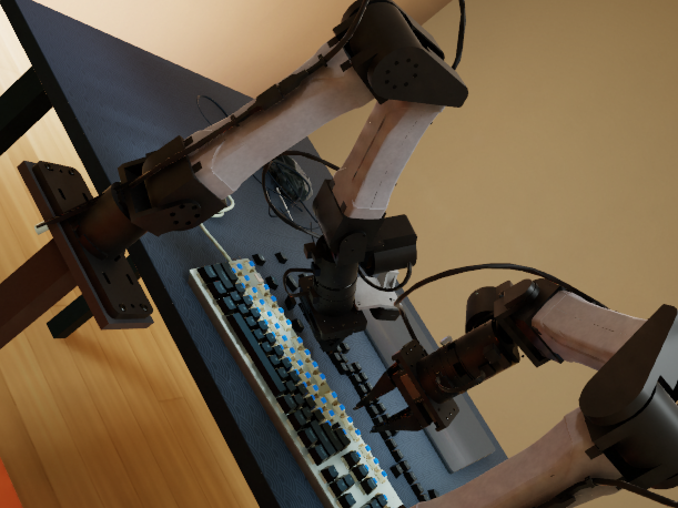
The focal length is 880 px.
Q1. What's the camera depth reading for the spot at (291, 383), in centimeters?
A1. 108.4

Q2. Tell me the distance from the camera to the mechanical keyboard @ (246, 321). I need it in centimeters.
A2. 109.3

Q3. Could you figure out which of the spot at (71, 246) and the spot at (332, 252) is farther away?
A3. spot at (332, 252)

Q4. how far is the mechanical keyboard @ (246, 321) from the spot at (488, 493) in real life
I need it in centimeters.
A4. 42.6

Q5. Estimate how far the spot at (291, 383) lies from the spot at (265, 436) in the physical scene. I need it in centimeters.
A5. 8.3

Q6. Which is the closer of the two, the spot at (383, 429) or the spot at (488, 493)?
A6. spot at (488, 493)

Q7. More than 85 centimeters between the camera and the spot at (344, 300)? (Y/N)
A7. Y

